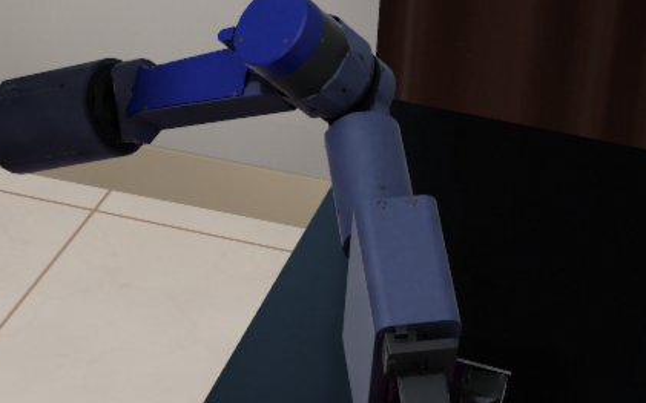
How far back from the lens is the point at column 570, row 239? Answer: about 173 cm
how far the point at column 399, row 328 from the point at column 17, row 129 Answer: about 38 cm
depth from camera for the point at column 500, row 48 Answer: about 279 cm
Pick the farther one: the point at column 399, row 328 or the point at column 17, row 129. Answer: the point at column 17, row 129
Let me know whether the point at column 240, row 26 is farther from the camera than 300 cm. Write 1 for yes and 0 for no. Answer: 0
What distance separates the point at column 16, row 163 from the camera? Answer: about 138 cm
